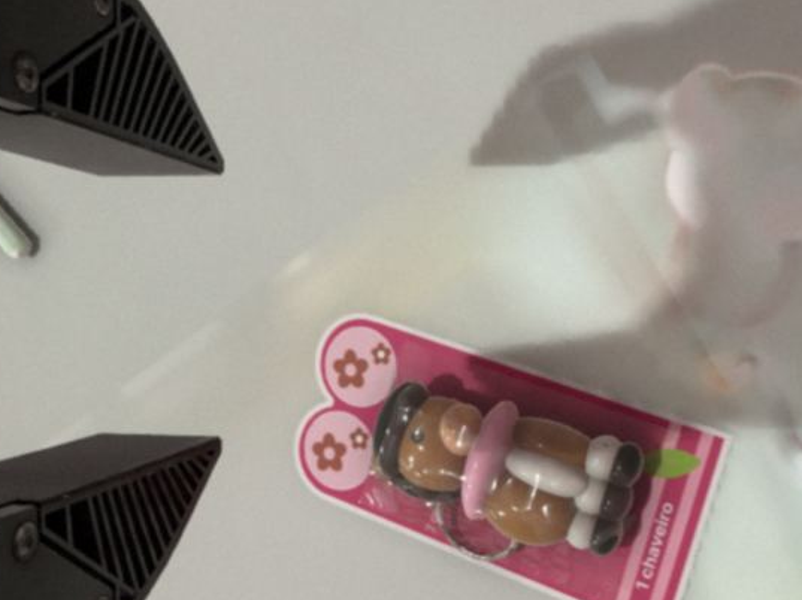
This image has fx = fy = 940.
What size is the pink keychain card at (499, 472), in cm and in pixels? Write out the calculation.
Actual span ≈ 12.7 cm
Endpoints: (310, 409), (700, 539)
Span in pixels = √((700 − 310)² + (539 − 409)²) = 411 px
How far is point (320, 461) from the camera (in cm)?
30.1
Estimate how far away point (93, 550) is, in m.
0.146
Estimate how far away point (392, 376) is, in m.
0.291
